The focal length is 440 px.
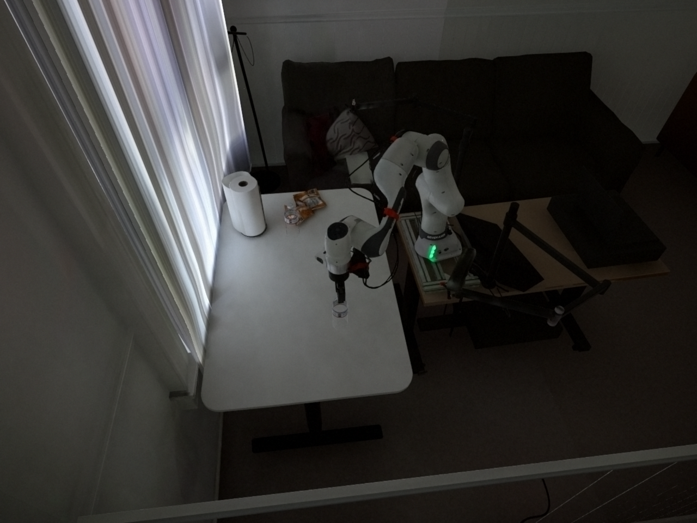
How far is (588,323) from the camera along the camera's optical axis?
2.739 metres

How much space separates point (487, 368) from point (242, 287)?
1.477 m

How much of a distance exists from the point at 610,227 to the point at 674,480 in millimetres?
1280

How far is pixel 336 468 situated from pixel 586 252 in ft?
5.212

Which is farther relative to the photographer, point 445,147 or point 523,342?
point 523,342

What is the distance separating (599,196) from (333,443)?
5.715 feet

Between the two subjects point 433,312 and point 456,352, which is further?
point 433,312

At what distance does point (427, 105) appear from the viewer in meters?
2.206

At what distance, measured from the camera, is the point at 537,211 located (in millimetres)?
2366

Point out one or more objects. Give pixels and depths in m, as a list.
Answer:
- snack bag (311, 198): 2.314 m
- water bottle (292, 218): 2.060 m
- white paper towel roll (237, 201): 2.002 m

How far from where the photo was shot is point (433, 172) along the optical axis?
1707mm

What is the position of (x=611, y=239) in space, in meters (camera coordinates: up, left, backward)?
(0.102, -1.214, -2.037)

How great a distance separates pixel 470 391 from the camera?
7.986ft

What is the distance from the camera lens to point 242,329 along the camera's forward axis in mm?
1815

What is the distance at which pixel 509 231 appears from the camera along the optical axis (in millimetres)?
1719

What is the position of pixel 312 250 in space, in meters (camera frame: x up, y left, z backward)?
(0.054, 0.174, -2.114)

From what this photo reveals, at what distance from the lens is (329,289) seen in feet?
6.425
